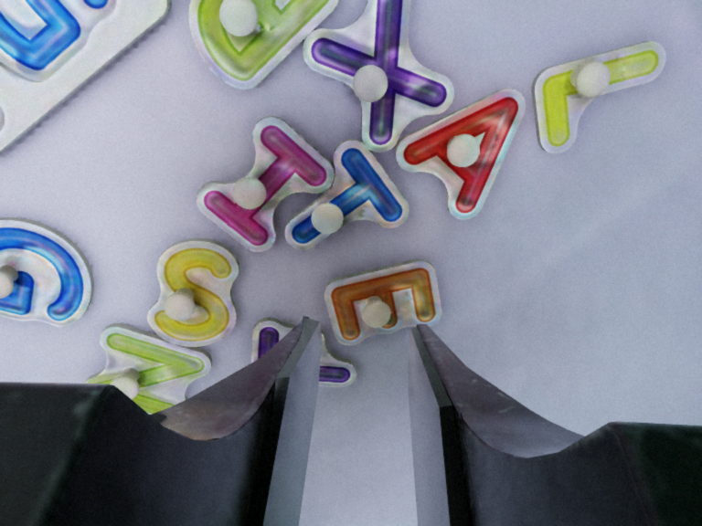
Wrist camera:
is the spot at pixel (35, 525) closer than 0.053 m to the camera yes
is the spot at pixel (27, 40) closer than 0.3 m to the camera yes
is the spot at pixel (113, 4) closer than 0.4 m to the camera yes
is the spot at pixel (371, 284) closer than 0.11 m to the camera no
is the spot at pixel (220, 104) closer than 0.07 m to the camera no
